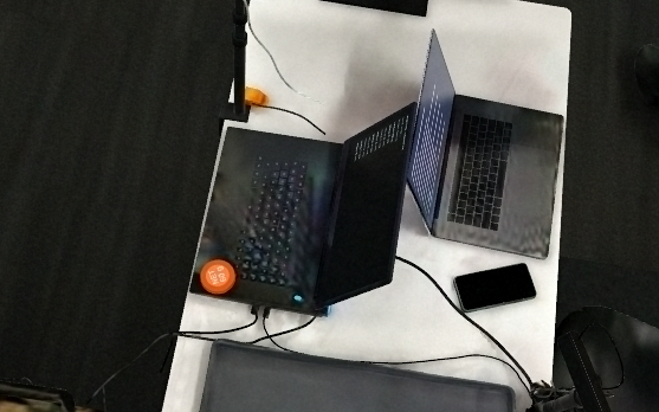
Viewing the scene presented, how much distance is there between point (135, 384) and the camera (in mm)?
2859

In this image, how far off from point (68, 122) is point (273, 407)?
4.772 feet

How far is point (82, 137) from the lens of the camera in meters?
3.175

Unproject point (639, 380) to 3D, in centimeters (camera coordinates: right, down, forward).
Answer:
(69.3, 39.0, 237.5)

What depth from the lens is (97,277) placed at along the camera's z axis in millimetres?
2985

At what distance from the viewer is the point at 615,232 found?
10.397ft

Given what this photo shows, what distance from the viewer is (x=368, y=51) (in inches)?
97.41

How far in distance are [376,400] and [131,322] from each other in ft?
3.443

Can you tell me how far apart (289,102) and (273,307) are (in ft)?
1.640

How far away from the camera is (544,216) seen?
7.561 feet

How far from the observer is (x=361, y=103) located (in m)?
2.411

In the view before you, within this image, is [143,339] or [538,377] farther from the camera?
[143,339]

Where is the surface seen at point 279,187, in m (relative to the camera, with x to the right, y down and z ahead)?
(-0.107, -0.039, 2.273)

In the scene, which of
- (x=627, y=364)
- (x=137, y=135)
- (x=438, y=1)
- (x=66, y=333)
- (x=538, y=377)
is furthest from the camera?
(x=137, y=135)

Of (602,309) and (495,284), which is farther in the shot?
(602,309)

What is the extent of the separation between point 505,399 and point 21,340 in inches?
55.84

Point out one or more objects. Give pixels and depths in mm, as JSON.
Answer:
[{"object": "grey laptop", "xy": [496, 198], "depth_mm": 2315}, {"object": "black laptop", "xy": [325, 212], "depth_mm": 2251}, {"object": "phone", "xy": [499, 291], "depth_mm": 2219}]

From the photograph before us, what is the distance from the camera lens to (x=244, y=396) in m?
2.092
